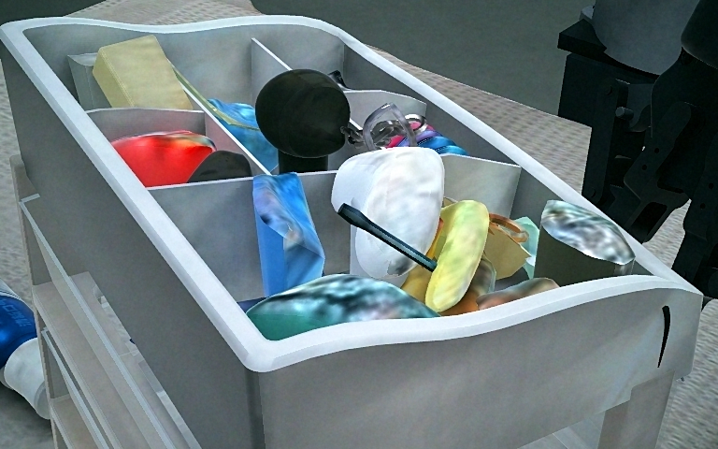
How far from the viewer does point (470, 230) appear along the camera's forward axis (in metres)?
0.326

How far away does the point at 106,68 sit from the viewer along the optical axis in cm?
38.4

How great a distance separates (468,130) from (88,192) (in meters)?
0.147

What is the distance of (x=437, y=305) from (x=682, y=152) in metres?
0.202

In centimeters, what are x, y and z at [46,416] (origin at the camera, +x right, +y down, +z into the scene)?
(-15.8, 9.7, 55.4)

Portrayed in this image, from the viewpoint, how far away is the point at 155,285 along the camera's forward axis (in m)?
0.293

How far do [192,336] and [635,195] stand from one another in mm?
266

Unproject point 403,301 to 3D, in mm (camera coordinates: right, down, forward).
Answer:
(12, 20, 290)

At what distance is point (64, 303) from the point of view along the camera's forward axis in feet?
1.434

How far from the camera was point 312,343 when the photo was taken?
0.818 feet

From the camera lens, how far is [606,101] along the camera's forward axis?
0.503 metres

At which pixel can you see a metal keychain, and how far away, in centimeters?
(404,124), 34.5 centimeters

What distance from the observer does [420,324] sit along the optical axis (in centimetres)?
26.9

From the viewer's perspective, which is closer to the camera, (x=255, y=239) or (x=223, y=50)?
(x=255, y=239)

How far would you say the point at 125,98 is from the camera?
14.95 inches

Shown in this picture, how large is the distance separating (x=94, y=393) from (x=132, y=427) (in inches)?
0.93

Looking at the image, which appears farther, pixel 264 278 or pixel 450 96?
pixel 450 96

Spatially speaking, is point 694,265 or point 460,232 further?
point 694,265
